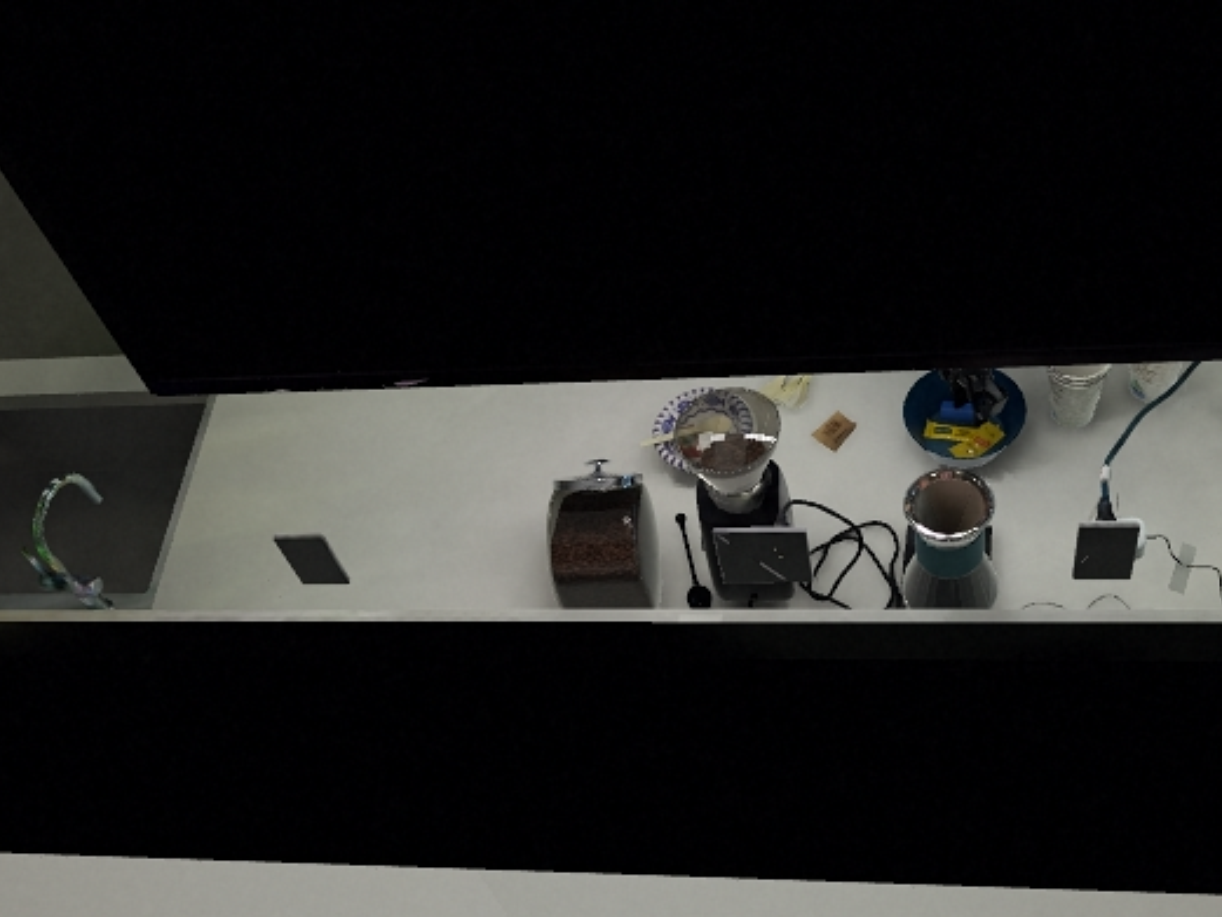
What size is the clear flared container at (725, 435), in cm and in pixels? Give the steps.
True size: about 13.8 cm
Edge pixels: (675, 447), (778, 412)
Size in the image = sqrt((778 - 675)^2 + (447 - 412)^2) = 109 px
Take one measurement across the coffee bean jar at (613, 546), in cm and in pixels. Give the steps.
True size: about 16.2 cm
Edge pixels: (547, 546), (659, 546)
Size in the image = 659 - 547 = 112 px
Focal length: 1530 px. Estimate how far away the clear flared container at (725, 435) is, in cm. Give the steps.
Depth = focal length * true size / size in the image = 1530 * 13.8 / 109 = 193.7 cm
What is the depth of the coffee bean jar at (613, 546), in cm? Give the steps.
Depth = focal length * true size / size in the image = 1530 * 16.2 / 112 = 221.3 cm
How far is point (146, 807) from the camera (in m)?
2.903
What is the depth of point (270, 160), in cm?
144.6
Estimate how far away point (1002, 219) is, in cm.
141.2
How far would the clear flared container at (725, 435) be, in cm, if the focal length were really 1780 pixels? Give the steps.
Depth = focal length * true size / size in the image = 1780 * 13.8 / 109 = 225.4 cm
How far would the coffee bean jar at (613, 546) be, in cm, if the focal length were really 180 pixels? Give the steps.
Depth = focal length * true size / size in the image = 180 * 16.2 / 112 = 26.0 cm
